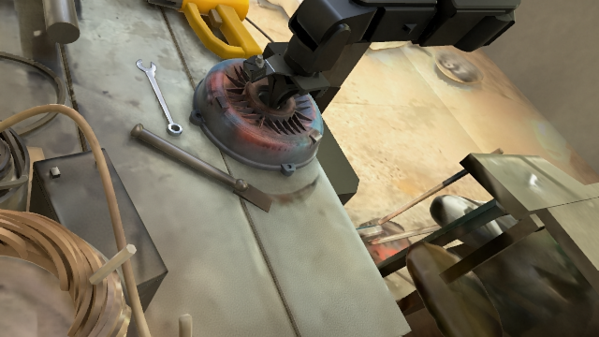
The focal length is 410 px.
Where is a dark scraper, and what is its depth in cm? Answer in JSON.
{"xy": [153, 139], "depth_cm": 57.2}
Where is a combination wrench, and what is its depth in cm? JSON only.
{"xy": [179, 129], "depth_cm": 61.9}
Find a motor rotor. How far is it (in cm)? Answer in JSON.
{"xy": [56, 30], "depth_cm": 54.8}
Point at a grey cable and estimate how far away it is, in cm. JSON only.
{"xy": [31, 64], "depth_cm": 56.4}
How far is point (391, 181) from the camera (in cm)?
233.6
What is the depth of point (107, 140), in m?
0.554
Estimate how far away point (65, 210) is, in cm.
36.5
